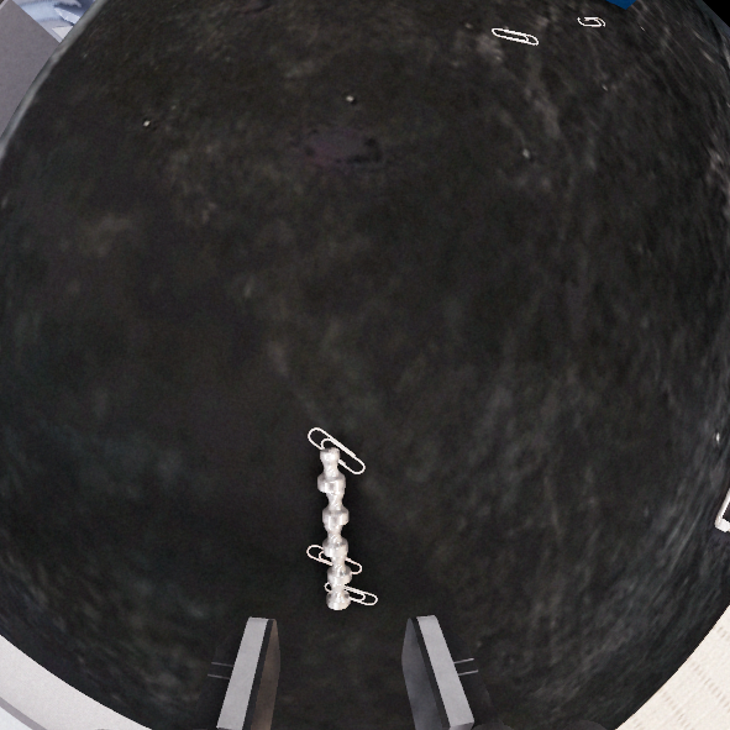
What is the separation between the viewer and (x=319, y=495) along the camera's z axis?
149mm

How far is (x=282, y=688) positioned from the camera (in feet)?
0.530

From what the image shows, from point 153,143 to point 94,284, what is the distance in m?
0.069

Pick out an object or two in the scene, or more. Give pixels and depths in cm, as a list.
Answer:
- white wire stand [723, 526]: 17.3 cm

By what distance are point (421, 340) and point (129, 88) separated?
7.35 inches

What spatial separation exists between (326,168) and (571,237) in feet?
0.364

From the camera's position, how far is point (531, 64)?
0.137 metres

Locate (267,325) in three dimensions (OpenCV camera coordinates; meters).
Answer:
(-0.037, -0.016, 0.140)

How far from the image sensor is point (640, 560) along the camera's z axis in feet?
0.569

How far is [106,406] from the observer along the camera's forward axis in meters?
0.137

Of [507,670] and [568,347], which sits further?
[507,670]

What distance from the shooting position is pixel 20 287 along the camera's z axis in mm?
126

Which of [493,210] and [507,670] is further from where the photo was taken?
[507,670]

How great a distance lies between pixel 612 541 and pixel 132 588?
272 mm

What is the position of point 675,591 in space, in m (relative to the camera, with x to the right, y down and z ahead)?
(0.252, 0.167, 0.184)

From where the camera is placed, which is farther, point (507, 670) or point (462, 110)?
point (507, 670)

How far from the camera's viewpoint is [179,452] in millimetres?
142

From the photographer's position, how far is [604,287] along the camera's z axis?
0.151 m
